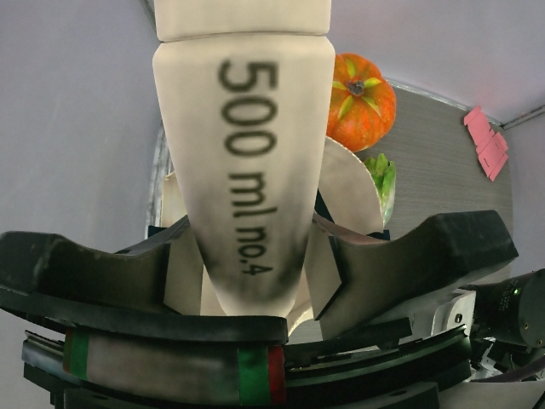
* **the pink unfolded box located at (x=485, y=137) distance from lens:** 57.2 cm
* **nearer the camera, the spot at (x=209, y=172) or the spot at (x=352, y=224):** the spot at (x=209, y=172)
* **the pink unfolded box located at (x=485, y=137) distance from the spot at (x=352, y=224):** 70.1 cm
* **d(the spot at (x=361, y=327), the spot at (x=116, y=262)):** 7.5 cm
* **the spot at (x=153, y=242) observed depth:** 8.3 cm
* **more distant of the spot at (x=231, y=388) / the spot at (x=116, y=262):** the spot at (x=116, y=262)
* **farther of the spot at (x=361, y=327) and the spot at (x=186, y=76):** the spot at (x=361, y=327)
